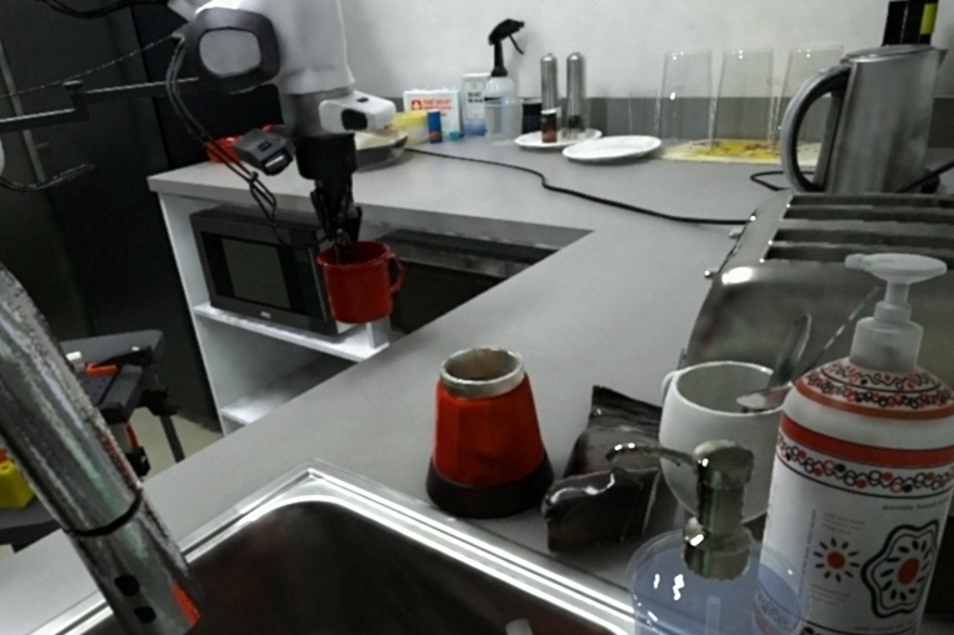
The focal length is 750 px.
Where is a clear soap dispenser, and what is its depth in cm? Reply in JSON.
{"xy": [757, 608], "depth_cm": 34.9}
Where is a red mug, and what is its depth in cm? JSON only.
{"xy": [353, 299], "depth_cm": 93.3}
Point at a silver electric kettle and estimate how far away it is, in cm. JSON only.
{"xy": [867, 84], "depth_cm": 107.2}
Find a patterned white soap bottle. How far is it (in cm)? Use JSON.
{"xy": [862, 544], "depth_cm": 40.3}
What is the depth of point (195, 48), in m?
0.817
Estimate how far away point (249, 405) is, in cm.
259.4
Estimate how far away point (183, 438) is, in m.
2.705
